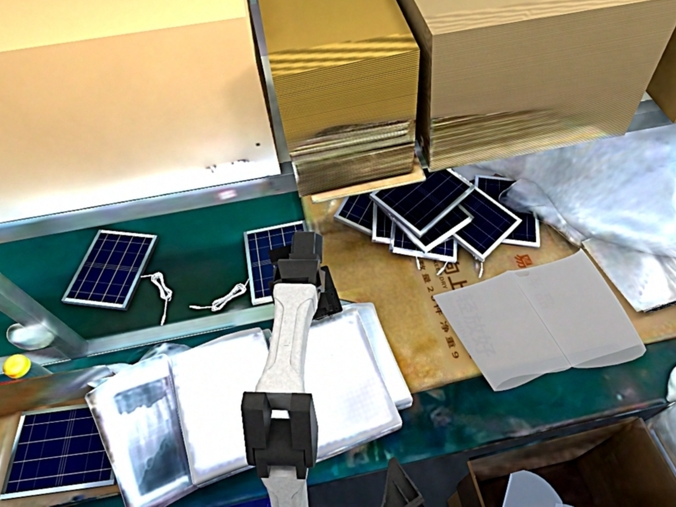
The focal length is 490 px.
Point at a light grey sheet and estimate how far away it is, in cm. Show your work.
Position in the image: (550, 307)
Edge pixels: (464, 347), (618, 300)
Size in the image = √((618 - 464)² + (347 - 300)²) = 161 px
Real size ≈ 38.1 cm
Distance = focal length × real size / size in the image = 490 × 38.1 / 161 = 116.0 cm
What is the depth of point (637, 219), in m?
1.105
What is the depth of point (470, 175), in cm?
137.6
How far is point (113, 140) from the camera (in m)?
0.714
